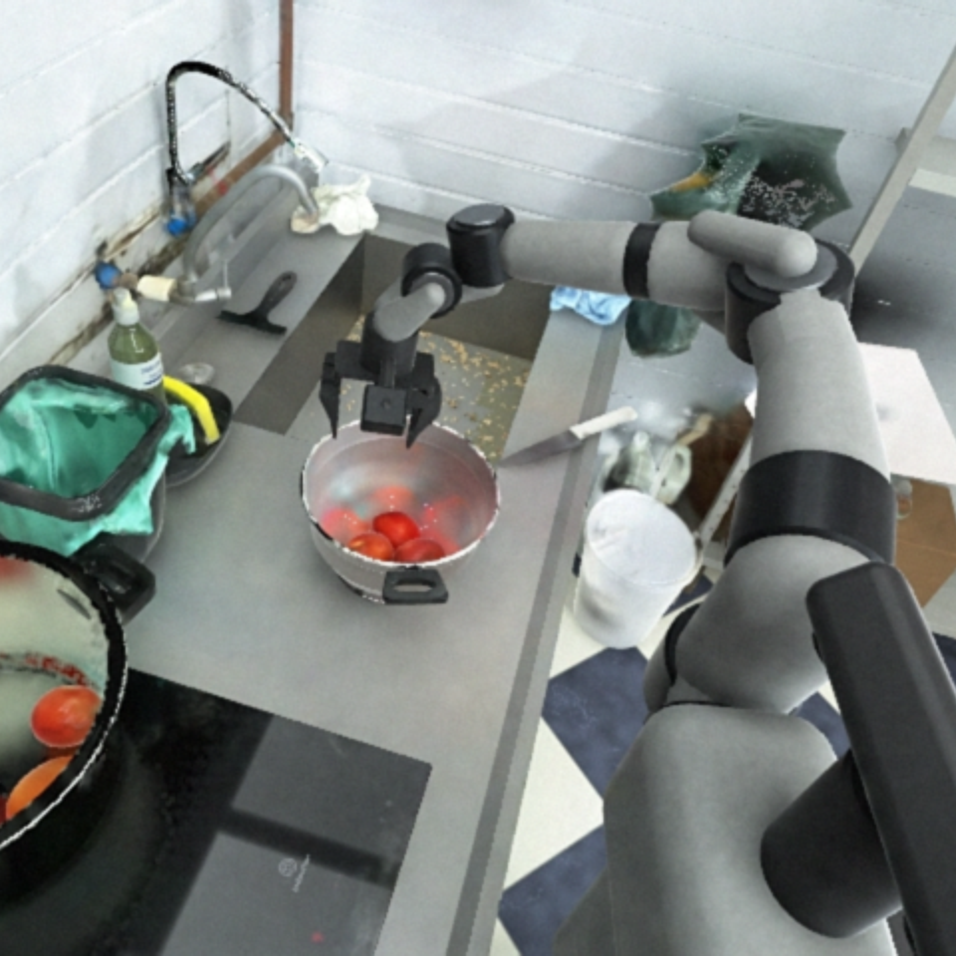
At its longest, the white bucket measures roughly 0.39 metres.
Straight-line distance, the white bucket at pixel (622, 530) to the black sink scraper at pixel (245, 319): 1.01 metres.
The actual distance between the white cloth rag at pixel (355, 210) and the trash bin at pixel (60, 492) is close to 0.87 metres.
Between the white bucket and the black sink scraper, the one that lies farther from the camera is the white bucket.
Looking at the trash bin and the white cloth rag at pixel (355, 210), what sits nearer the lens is the trash bin.
